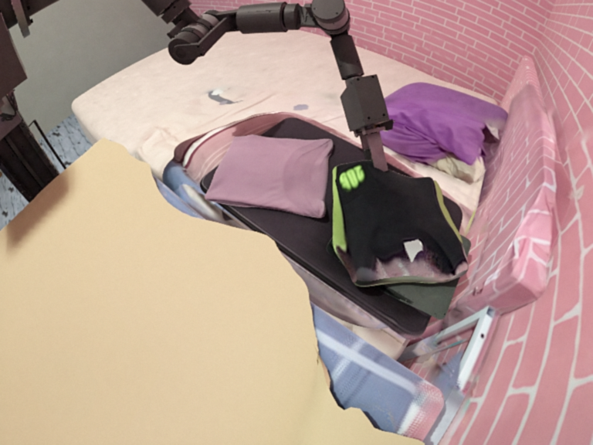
Along the camera's viewing axis, the crumpled cloth at pixel column 445, row 166 is 0.743 m out.
Seen from the camera, the purple pillow at pixel column 432, row 109 lies at a depth of 0.769 m.
In terms of distance to the camera, between the spot at column 225, row 283 and the spot at column 298, row 387 the larger belongs to the spot at column 225, row 283.
The distance from the camera to the spot at column 185, row 295 is 0.247 m.
